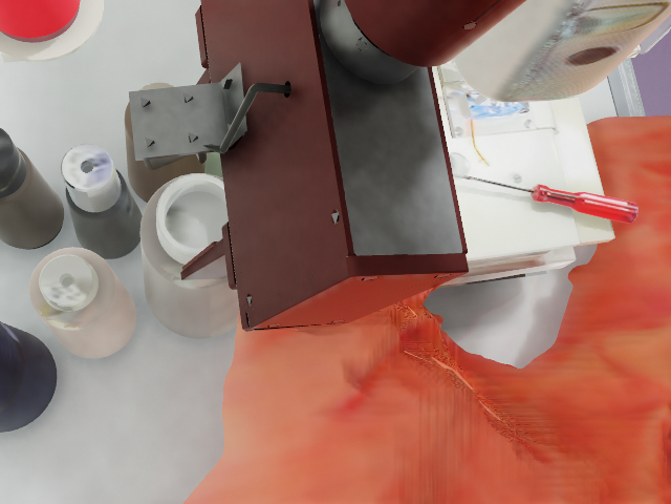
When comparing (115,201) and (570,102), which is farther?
(570,102)

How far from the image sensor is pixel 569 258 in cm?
56.1

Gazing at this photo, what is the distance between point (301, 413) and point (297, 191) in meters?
0.17

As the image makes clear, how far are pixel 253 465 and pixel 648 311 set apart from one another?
0.999ft

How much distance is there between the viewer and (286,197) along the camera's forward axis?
26.9 cm

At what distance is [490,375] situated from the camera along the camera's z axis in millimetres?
541

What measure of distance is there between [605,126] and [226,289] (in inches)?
13.33

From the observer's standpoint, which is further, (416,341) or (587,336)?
(587,336)

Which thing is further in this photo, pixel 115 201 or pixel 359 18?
pixel 115 201

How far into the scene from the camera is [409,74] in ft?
0.85

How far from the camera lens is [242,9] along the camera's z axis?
0.30m

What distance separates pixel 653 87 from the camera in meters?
1.19

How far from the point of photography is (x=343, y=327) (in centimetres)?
42.3

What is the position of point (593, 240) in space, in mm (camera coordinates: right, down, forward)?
(161, -7, 512)

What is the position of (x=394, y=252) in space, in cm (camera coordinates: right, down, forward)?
(1.8, 0.0, 24.4)

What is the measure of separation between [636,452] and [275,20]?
1.168ft

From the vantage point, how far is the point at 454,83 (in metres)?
0.53
